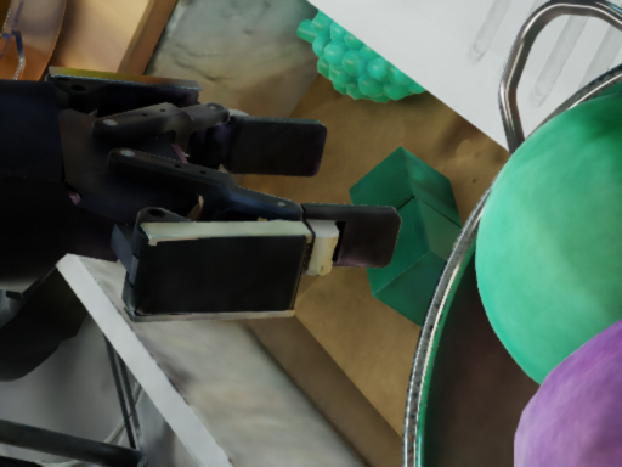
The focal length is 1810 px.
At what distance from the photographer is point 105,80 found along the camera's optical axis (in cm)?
67.8

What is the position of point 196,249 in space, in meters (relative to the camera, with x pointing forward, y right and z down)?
(0.573, -0.036, 0.005)

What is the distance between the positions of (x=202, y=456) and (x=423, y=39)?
6.84 inches

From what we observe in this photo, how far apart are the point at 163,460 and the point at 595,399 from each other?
4.896 feet

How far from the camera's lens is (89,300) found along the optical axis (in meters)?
0.749

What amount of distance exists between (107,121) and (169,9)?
132mm

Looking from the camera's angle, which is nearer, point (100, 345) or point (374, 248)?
point (374, 248)

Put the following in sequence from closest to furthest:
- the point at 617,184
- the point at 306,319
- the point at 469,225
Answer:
the point at 617,184
the point at 469,225
the point at 306,319

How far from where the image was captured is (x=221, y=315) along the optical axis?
59.1 cm

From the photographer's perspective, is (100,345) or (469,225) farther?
(100,345)

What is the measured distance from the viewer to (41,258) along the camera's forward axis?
59.6 cm

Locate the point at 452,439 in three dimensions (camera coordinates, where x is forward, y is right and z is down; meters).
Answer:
(0.383, 0.030, 0.044)

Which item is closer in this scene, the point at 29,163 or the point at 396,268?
the point at 29,163

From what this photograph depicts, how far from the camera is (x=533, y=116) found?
0.529 meters

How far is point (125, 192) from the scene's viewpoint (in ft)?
1.971

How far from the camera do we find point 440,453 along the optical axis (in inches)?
14.97

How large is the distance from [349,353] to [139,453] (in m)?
1.014

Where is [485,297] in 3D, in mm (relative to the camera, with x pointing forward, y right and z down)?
(350, 34, 12)

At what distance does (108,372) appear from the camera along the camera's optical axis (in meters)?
1.886

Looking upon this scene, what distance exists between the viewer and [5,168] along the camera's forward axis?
581 millimetres

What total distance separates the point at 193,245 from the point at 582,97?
228 mm

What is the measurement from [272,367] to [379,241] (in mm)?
136

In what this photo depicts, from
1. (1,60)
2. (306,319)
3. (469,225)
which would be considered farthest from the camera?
(1,60)
